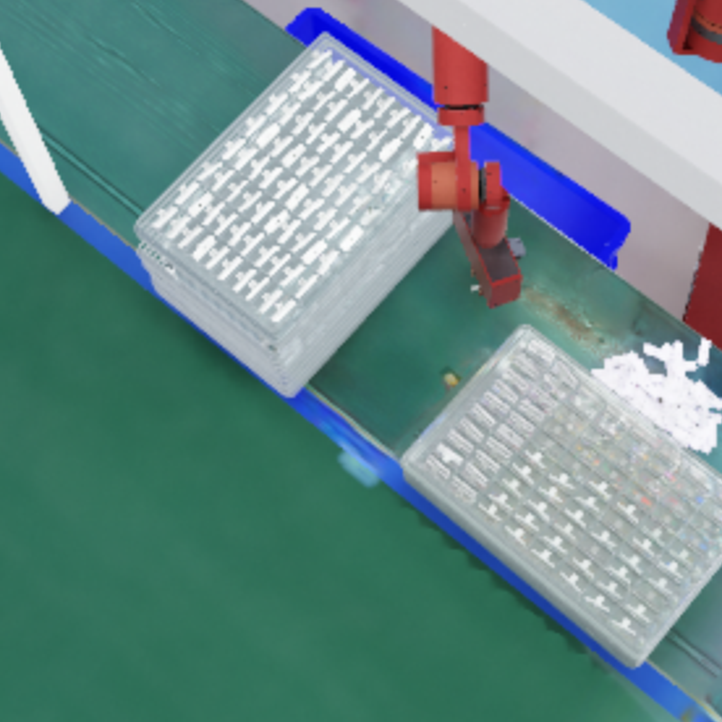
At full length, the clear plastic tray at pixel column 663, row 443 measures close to 0.39 m.
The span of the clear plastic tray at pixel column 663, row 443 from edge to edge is 0.25 m.
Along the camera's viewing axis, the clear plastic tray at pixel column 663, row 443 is 2.00 m out.
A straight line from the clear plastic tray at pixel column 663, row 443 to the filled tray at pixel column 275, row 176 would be 0.61 m long.
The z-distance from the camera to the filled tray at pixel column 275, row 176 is 2.05 m.
